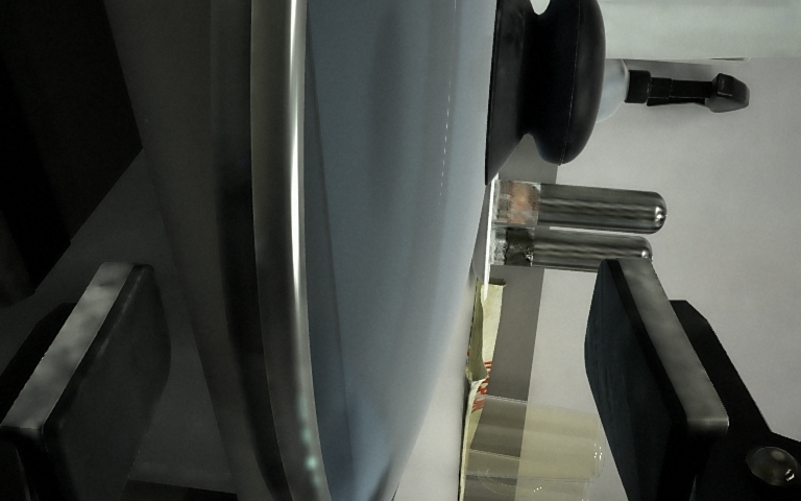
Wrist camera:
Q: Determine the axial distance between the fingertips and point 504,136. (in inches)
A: 2.8 in
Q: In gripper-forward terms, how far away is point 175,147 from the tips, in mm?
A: 46 mm
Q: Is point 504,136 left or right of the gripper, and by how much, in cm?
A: Right: 2.9 cm
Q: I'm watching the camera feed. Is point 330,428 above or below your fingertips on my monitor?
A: Below
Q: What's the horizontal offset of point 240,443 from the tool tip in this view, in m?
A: Left: 0.044 m
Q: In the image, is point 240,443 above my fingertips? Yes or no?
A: No
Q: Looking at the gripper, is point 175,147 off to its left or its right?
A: Left
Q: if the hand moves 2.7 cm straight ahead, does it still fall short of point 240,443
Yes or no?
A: Yes
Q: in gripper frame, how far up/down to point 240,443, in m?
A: Down: 0.098 m
